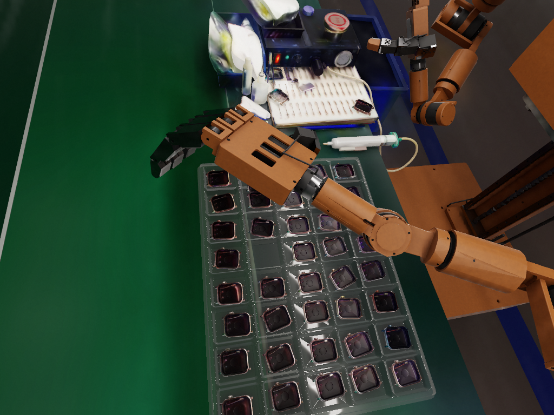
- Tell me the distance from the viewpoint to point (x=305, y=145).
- 550 mm.
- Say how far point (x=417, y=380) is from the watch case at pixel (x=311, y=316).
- 202 mm.
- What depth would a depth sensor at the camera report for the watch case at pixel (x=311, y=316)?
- 567 mm.
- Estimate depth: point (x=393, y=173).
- 1271 mm.
